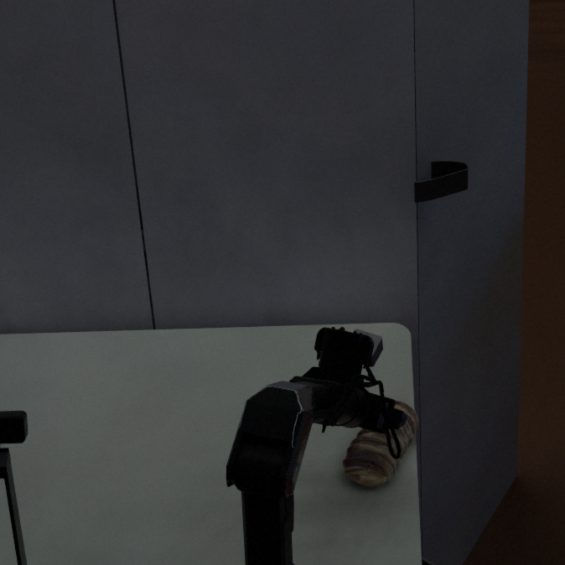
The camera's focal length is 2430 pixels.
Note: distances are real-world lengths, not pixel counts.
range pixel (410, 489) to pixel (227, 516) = 26 centimetres
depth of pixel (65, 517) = 341 centimetres
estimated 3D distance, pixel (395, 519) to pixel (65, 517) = 46 centimetres
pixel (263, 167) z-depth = 346 centimetres
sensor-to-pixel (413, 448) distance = 348 centimetres
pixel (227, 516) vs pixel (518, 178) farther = pixel (518, 178)
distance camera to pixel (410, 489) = 342 centimetres
